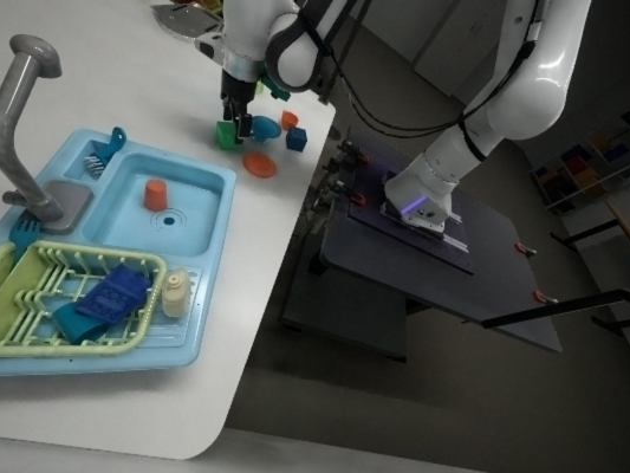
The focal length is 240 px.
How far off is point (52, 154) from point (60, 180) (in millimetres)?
177

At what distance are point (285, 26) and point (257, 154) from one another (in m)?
0.356

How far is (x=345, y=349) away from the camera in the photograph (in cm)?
122.8

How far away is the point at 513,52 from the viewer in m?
0.348

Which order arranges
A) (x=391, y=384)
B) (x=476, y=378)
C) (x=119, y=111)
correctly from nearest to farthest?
(x=119, y=111)
(x=391, y=384)
(x=476, y=378)

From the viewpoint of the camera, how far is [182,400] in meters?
0.413

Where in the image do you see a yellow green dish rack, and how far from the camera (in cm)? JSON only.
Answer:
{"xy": [4, 310], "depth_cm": 33.4}

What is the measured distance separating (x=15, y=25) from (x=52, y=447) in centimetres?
90.0

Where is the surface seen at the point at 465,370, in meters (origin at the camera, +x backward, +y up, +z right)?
(-1.447, -0.880, 0.994)

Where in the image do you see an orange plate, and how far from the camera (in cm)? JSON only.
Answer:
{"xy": [264, 166], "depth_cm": 72.1}

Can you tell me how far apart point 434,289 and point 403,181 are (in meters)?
0.299

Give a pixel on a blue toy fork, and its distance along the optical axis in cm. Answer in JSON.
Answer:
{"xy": [19, 241], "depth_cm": 35.2}

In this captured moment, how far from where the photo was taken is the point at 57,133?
553mm

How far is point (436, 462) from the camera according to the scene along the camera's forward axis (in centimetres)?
111.6

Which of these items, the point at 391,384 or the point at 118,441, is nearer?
the point at 118,441

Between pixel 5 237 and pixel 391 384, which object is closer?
pixel 5 237

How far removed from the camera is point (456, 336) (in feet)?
5.119

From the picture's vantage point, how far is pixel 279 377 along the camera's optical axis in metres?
1.060

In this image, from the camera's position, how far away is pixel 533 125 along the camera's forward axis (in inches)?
13.51

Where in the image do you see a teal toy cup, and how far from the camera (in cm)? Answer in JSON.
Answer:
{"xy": [70, 325], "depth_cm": 34.9}

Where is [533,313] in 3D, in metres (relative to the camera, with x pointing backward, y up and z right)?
(-0.504, -0.184, 0.520)

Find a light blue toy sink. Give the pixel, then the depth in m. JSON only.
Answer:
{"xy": [103, 220], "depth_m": 0.457}
